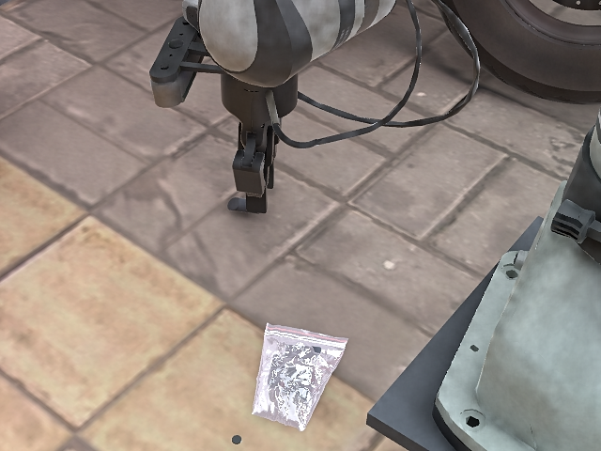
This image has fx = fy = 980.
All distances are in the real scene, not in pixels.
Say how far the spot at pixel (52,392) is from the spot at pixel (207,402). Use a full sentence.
The spot at pixel (52,392) and the spot at pixel (207,402) sit about 0.139 m from each other.
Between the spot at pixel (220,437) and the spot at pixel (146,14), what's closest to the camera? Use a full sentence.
Of the spot at pixel (220,437) and the spot at pixel (146,14), nearest the camera position is the spot at pixel (220,437).
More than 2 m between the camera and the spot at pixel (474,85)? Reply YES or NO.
NO.
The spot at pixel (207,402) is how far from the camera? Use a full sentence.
From the viewpoint of this photo, the spot at pixel (207,402) is 0.872 m away.
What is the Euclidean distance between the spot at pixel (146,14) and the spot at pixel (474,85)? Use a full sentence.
The spot at pixel (146,14) and the spot at pixel (474,85) sit about 0.682 m from each other.
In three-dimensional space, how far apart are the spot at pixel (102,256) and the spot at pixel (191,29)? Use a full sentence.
The spot at pixel (191,29) lies at a distance from the spot at pixel (102,256) of about 0.247 m.
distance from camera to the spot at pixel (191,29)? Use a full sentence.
In this image, the depth of the spot at pixel (191,29) is roughly 0.956 m.
